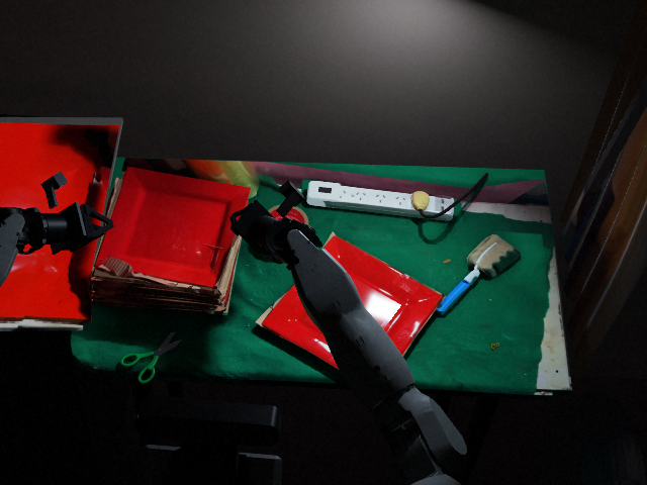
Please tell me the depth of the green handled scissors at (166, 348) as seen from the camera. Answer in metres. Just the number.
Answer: 2.09
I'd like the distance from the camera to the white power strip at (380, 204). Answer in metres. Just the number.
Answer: 2.29
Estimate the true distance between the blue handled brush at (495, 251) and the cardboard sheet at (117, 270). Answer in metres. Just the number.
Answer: 0.74
